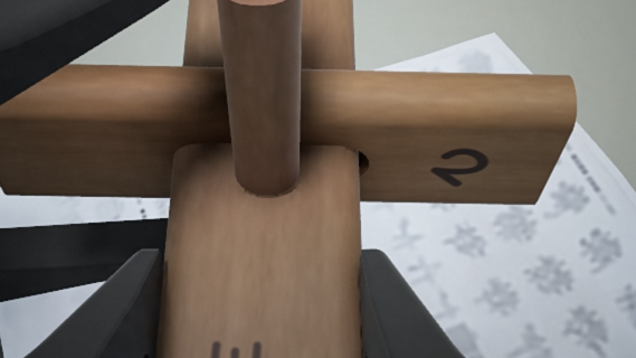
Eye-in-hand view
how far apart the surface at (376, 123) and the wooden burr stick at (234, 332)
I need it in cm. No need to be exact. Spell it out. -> four centimetres
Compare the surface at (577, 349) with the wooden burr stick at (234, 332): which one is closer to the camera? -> the wooden burr stick at (234, 332)
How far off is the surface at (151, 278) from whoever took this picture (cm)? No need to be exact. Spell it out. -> eleven centimetres
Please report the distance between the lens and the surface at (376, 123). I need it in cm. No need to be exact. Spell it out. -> thirteen centimetres
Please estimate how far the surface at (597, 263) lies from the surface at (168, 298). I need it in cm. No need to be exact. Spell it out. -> twenty-nine centimetres
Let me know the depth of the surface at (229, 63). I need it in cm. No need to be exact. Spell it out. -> ten centimetres
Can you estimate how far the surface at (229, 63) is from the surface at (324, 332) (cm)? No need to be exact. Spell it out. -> four centimetres
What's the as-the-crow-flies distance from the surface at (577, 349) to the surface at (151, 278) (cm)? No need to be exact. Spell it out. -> twenty-eight centimetres
